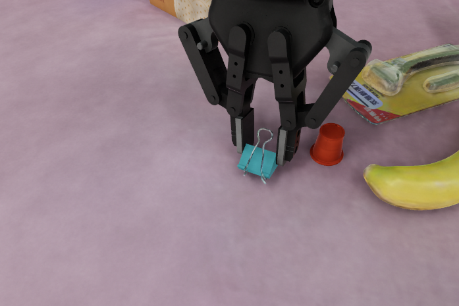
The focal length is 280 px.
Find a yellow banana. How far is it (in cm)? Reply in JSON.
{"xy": [450, 179], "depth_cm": 20.3}
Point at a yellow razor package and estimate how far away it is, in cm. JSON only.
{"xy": [374, 83], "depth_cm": 31.7}
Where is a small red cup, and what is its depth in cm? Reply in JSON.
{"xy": [332, 147], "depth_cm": 24.1}
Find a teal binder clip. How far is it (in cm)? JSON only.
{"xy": [260, 162], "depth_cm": 23.7}
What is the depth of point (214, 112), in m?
0.305
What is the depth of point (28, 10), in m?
0.483
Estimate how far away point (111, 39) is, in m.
0.413
